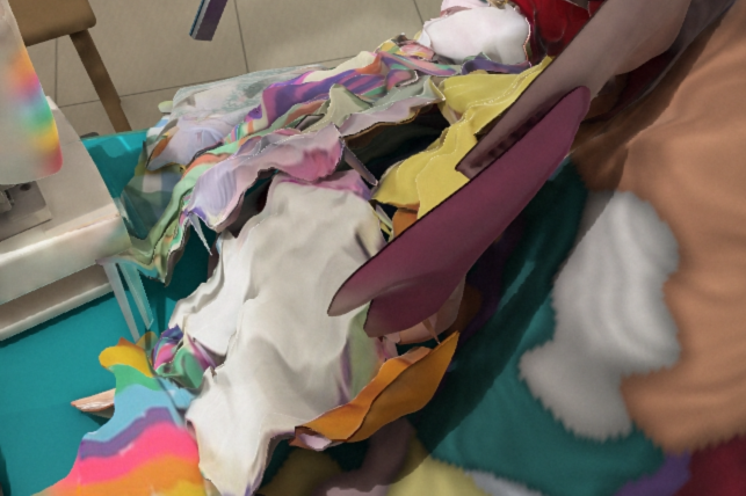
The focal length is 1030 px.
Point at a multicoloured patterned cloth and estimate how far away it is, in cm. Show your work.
Pixel: (303, 114)
Opposite edges: (108, 277), (432, 62)
Apparent span = √((432 − 108)² + (277 − 62)²) = 389 px
Physical span ≈ 34.2 cm
Depth = focal length × physical span ÷ apparent span = 1030 × 34.2 ÷ 389 = 90.6 cm
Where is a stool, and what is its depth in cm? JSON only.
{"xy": [64, 12], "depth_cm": 185.5}
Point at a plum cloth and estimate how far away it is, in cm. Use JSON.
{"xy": [480, 208], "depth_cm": 54.6}
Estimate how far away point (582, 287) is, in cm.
59.3
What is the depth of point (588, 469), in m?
0.590
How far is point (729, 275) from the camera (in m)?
0.582
